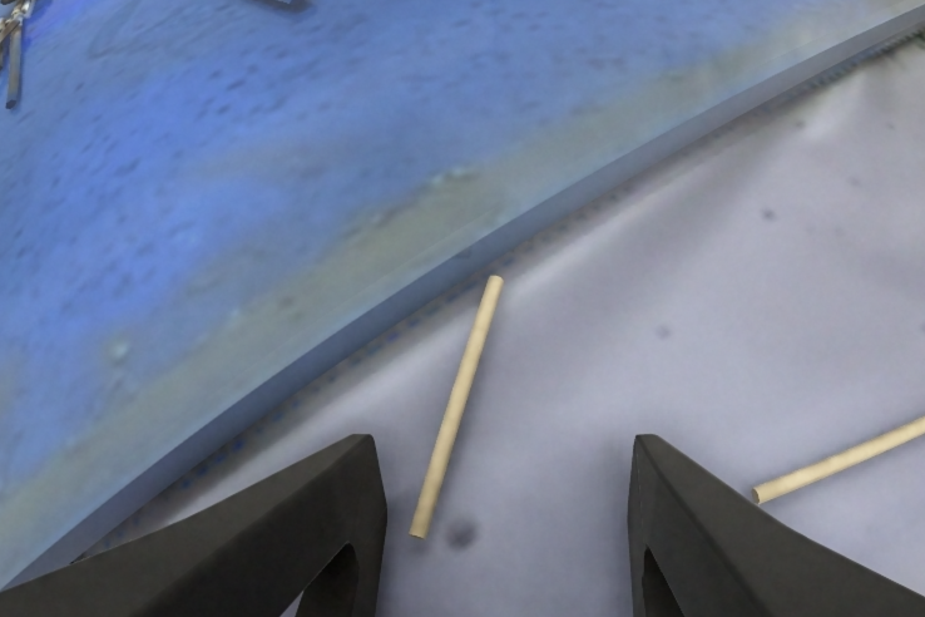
What distance lies between the thin wooden stick at pixel (494, 285) and the tips of the gripper? -> approx. 3.1 cm
How far does the camera sit from the spot at pixel (454, 406)? -> approx. 8.8 cm
Give the vertical distance between the gripper's pointing direction and the spot at pixel (454, 406) in the hand-mounted camera view. -> 0.4 cm up
What's the lateral misalignment of the spot at pixel (454, 406) relative to the jaws? -> 0.8 cm to the left
